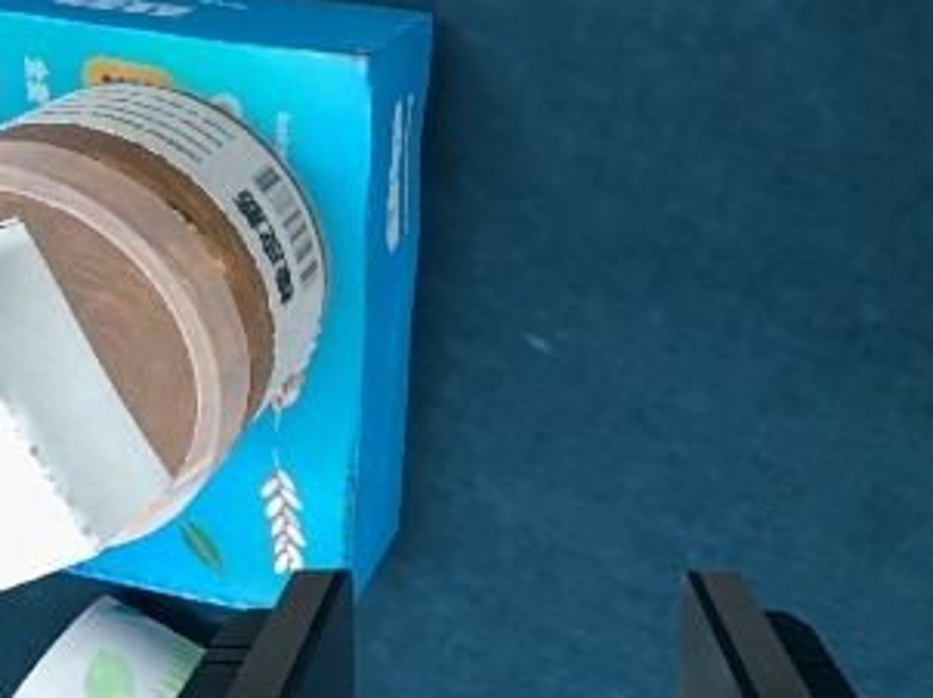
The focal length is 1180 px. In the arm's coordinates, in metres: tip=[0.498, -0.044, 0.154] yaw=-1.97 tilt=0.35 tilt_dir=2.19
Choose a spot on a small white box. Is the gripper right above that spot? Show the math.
Small white box: pixel (50, 464)
Spot straight below the gripper: (646, 182)
Gap right in the picture ≈ -0.087 m
Gap up in the picture ≈ -0.010 m
Picture right, in the arm's axes = (cos(yaw), sin(yaw)) = (cos(-1.97), sin(-1.97)) = (-0.389, -0.921)
Picture up, in the arm's axes = (-sin(yaw), cos(yaw)) = (0.921, -0.389)
Move = gap right × picture right + gap up × picture up = -0.087 × (-0.389, -0.921) + (-0.010) × (0.921, -0.389) = (0.025, 0.084) m
New position = tip + move = (0.498, -0.044) + (0.025, 0.084) = (0.523, 0.040) m
Length of the move = √(0.025² + 0.084²) = 0.088 m
Lined up (within 0.02 m)? 0.088 ≥ 0.02, so no
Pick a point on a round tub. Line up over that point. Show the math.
Round tub: pixel (242, 205)
Spot straight below the gripper: (646, 182)
Gap right in the picture ≈ -0.076 m
Gap up in the picture ≈ 0.017 m
Picture right, in the arm's axes = (cos(yaw), sin(yaw)) = (cos(-1.97), sin(-1.97)) = (-0.389, -0.921)
Picture up, in the arm's axes = (-sin(yaw), cos(yaw)) = (0.921, -0.389)
Move = gap right × picture right + gap up × picture up = -0.076 × (-0.389, -0.921) + 0.017 × (0.921, -0.389) = (0.045, 0.063) m
New position = tip + move = (0.498, -0.044) + (0.045, 0.063) = (0.543, 0.019) m
Length of the move = √(0.045² + 0.063²) = 0.077 m
Lined up to begin with (within 0.02 m)? 0.077 ≥ 0.02, so no
